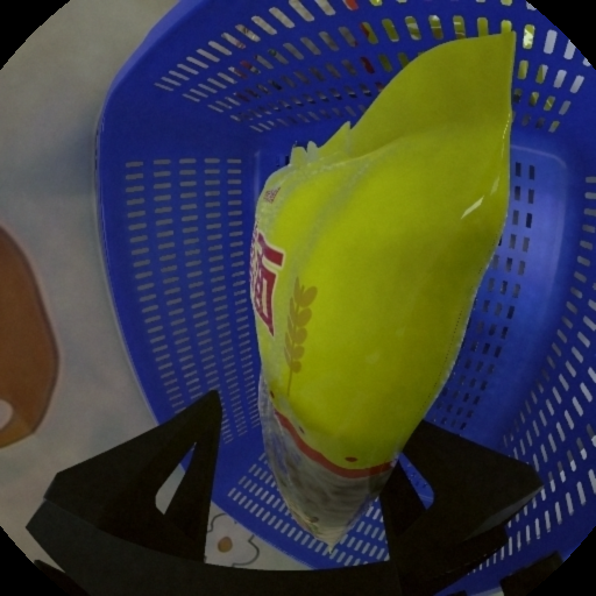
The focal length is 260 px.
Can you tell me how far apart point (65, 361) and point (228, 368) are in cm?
12.8

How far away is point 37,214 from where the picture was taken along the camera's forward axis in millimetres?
78

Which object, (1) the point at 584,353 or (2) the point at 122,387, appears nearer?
(1) the point at 584,353

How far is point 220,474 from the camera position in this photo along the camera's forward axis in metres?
0.21

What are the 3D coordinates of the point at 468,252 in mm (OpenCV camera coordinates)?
(21, -6, 27)

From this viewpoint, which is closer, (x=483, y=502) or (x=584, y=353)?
(x=483, y=502)

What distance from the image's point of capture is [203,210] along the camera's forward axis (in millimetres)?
153

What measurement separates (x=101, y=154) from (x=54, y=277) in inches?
2.83

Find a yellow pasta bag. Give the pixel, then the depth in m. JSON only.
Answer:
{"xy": [375, 231], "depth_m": 0.035}

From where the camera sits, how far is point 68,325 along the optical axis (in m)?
0.11

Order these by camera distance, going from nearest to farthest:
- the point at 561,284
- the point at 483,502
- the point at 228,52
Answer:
the point at 483,502 → the point at 561,284 → the point at 228,52

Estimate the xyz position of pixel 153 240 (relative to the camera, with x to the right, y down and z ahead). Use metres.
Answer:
(-0.087, -0.035, 0.136)

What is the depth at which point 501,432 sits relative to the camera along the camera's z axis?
11.2 centimetres

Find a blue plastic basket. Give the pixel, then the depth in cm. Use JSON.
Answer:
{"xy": [151, 128], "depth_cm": 11.0}

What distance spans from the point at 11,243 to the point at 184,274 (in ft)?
0.36

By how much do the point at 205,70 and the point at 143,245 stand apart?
102mm

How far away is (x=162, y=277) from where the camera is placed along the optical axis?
0.480ft

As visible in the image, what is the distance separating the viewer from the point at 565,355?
71mm

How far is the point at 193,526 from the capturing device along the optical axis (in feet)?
0.20
